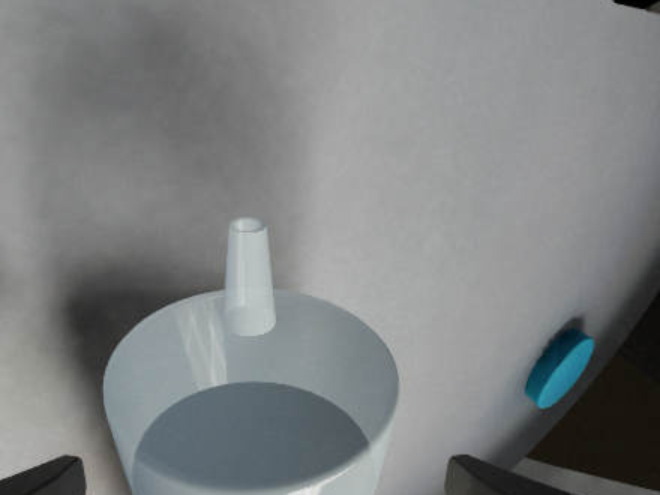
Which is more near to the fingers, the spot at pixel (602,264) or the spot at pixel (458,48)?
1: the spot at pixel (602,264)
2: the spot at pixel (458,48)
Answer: 2
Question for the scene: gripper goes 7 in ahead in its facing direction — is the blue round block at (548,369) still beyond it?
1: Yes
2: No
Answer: 2
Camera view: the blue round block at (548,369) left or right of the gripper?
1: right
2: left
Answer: 1
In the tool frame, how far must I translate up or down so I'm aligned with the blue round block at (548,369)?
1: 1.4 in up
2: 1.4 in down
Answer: 2
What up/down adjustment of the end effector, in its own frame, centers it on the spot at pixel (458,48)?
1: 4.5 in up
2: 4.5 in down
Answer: 1
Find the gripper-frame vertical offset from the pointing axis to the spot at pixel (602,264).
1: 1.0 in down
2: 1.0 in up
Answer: 2
